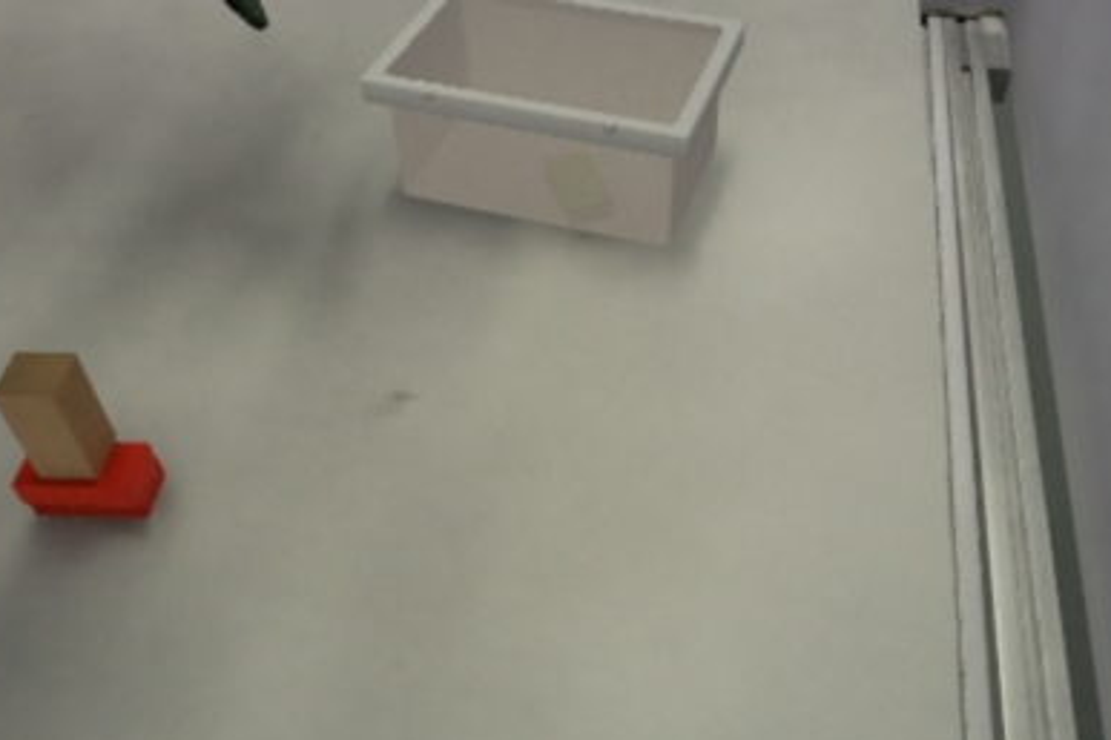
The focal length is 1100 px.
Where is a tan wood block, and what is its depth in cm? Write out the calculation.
Position in the image: (41, 402)
Edge pixels: (23, 352), (85, 478)
Size in pixels = √((85 − 23)² + (478 − 352)²) = 140 px
Actual size ≈ 5.8 cm
Depth = focal length × actual size ÷ size in pixels = 1100 × 5.8 ÷ 140 = 45.6 cm
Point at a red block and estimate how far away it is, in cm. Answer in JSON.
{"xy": [116, 491], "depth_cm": 46.1}
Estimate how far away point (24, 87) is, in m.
0.724
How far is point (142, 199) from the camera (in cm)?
64.0
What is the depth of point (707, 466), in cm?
50.0
